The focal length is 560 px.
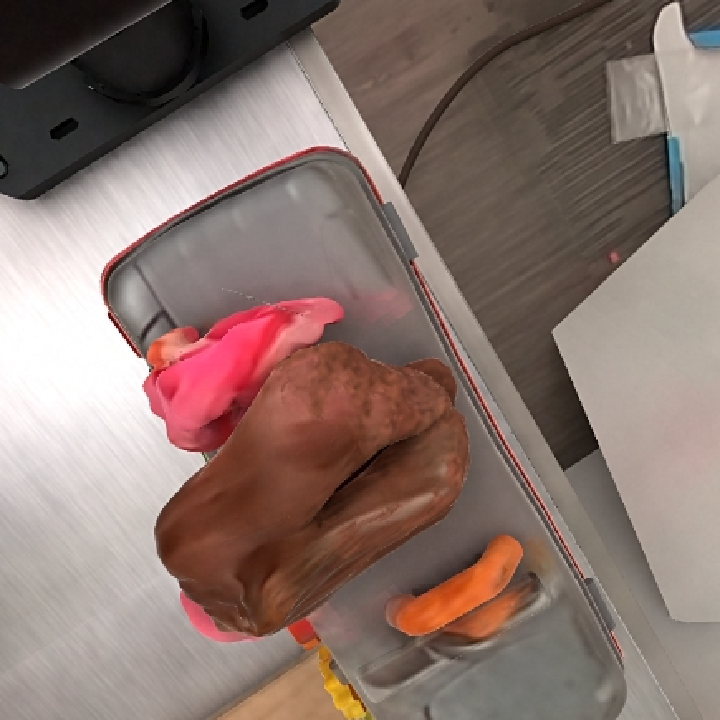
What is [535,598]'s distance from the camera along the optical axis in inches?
7.86

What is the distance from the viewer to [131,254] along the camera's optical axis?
22.1cm

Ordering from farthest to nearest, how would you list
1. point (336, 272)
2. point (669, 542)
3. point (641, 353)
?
point (641, 353) > point (669, 542) > point (336, 272)

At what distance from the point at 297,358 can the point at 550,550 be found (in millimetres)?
131

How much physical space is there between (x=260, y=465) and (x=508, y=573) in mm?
103

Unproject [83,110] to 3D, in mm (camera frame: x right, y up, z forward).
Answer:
(-130, 119, 314)

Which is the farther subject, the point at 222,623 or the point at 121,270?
the point at 121,270

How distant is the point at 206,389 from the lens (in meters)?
0.158

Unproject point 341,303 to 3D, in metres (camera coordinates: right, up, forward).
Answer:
(-0.004, 0.018, 0.199)

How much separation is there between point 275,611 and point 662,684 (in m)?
0.340

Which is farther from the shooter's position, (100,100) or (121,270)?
(100,100)

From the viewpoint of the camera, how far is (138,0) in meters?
0.206

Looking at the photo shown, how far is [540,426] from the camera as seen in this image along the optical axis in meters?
1.018

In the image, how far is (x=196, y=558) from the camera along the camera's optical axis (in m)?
0.152

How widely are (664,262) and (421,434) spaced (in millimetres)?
860

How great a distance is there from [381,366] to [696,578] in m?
0.629

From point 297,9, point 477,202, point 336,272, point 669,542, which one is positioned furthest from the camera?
point 477,202

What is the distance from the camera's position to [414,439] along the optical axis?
0.161m

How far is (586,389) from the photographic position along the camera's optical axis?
855mm

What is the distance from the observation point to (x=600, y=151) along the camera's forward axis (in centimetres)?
96.6

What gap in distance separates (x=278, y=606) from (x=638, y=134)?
106.3 centimetres

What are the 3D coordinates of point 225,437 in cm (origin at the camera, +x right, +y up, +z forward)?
(-4.0, -2.5, 18.2)

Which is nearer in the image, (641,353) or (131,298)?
(131,298)
